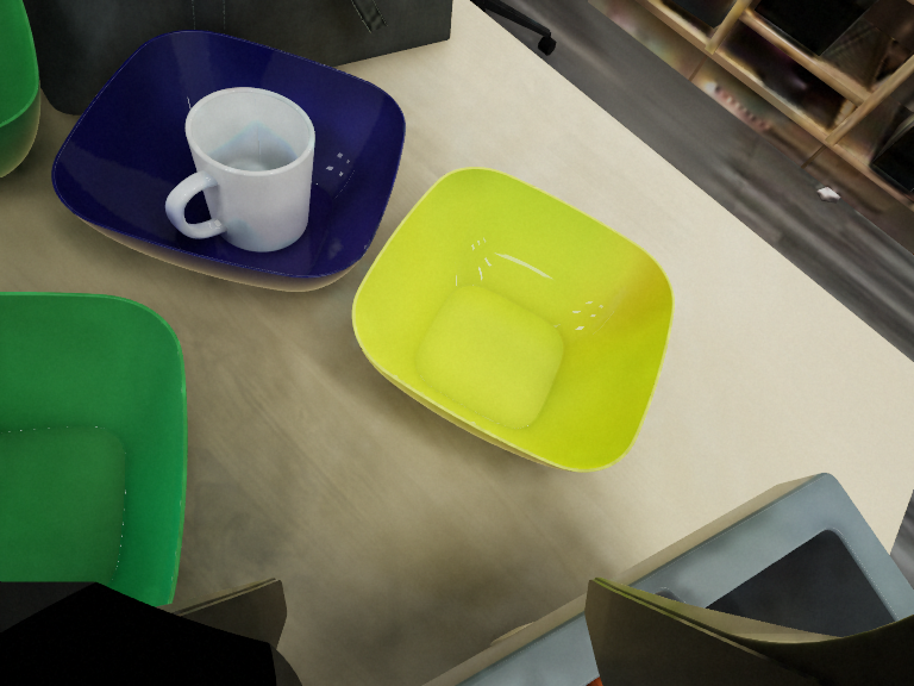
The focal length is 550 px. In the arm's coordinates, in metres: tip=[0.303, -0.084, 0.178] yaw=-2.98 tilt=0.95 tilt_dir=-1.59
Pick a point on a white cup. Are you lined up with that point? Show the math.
White cup: pixel (270, 204)
Where the gripper would land if lowered vertically: (355, 618)
Error right in the picture ≈ -0.083 m
Error up in the picture ≈ 0.248 m
Picture right, in the arm's axes = (cos(yaw), sin(yaw)) = (cos(-2.98), sin(-2.98)) = (-0.987, -0.161)
Picture up, in the arm's axes = (-sin(yaw), cos(yaw)) = (0.161, -0.987)
Move = error right · picture right + error up · picture up = -0.083 · (-0.987, -0.161) + 0.248 · (0.161, -0.987) = (0.122, -0.231) m
New position = tip + move = (0.303, -0.084) + (0.122, -0.231) = (0.425, -0.315) m
Length of the move = √(0.122² + (-0.231)²) = 0.261 m
Lined up (within 0.02 m)? 0.261 ≥ 0.02, so no
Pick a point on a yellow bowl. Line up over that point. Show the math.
Yellow bowl: pixel (512, 311)
Where the gripper would land if lowered vertically: (355, 618)
Error right in the picture ≈ 0.108 m
Error up in the picture ≈ 0.226 m
Picture right, in the arm's axes = (cos(yaw), sin(yaw)) = (cos(-2.98), sin(-2.98)) = (-0.987, -0.161)
Picture up, in the arm's axes = (-sin(yaw), cos(yaw)) = (0.161, -0.987)
Move = error right · picture right + error up · picture up = 0.108 · (-0.987, -0.161) + 0.226 · (0.161, -0.987) = (-0.070, -0.240) m
New position = tip + move = (0.303, -0.084) + (-0.070, -0.240) = (0.233, -0.324) m
Length of the move = √((-0.070)² + (-0.240)²) = 0.250 m
Already lined up (within 0.02 m)? 0.250 ≥ 0.02, so no
